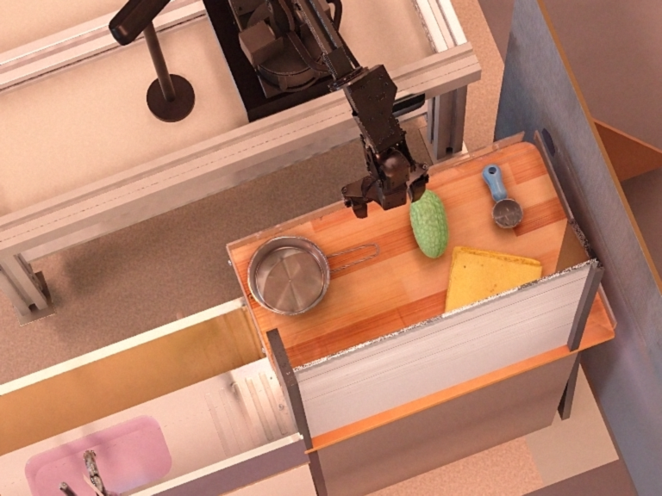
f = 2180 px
What distance separates the long white strip located at (137, 338) from the green bitter gourd located at (427, 209)? Give it in meters. Format: JSON
Answer: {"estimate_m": 0.4}
Please report the distance between the lens and the long white strip located at (137, 338). Give it in meters. Format: JSON
Answer: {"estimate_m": 2.7}
Give me the depth of the spot at (186, 121). Give it in meters. Format: JSON
Answer: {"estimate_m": 2.7}
How far is the green bitter gourd located at (427, 209) from where the picture was taken? Give it in meters. Format: JSON
Answer: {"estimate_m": 2.6}
